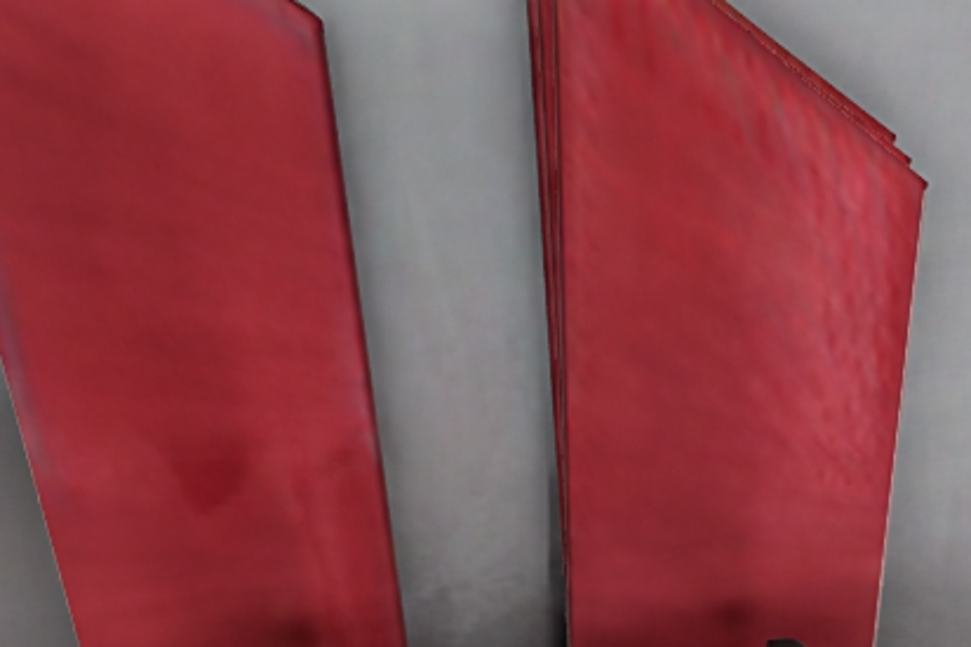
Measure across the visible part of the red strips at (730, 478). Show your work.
Physical span ~ 3.3 cm
Edge pixels: (564, 483), (895, 475)
Span in the image = sqrt((895 - 564)**2 + (483 - 475)**2) = 331 px
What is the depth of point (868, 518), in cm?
10.8
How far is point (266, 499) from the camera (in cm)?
10.5
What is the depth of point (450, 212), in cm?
10.1
